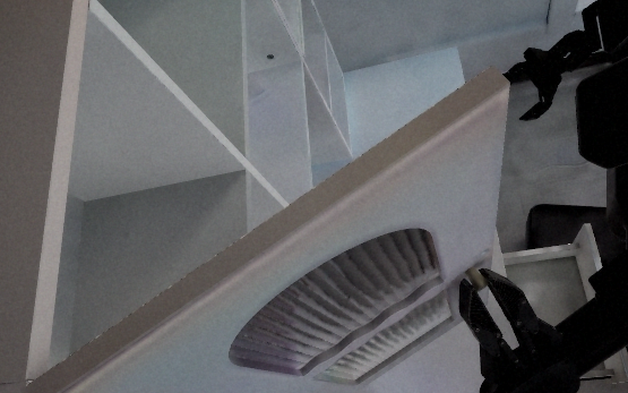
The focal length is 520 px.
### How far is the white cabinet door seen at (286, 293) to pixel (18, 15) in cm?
Approx. 29 cm.

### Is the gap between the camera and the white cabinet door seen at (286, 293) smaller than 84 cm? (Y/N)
Y.

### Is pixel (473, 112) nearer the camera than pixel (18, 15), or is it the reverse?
Pixel (473, 112).

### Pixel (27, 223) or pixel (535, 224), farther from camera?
Pixel (535, 224).

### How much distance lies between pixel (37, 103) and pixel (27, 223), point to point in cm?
Approx. 9 cm.

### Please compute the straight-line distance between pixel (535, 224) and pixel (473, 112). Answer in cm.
Approx. 175 cm.

